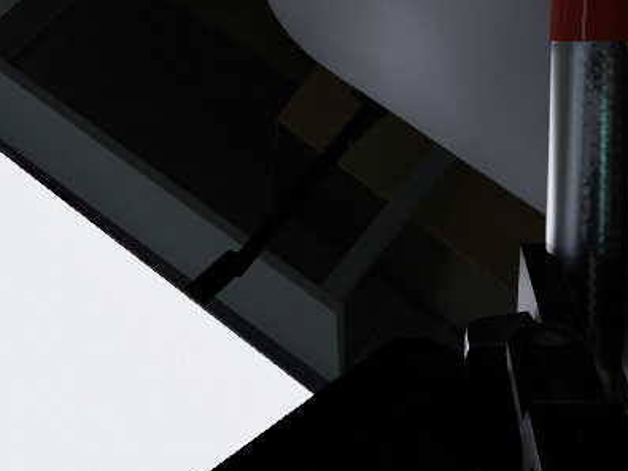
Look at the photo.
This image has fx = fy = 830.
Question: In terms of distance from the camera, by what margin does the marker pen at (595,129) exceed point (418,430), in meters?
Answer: 0.030

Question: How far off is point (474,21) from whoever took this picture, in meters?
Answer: 0.447

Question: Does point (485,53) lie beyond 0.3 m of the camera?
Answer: Yes.

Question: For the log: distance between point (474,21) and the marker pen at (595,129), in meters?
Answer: 0.321

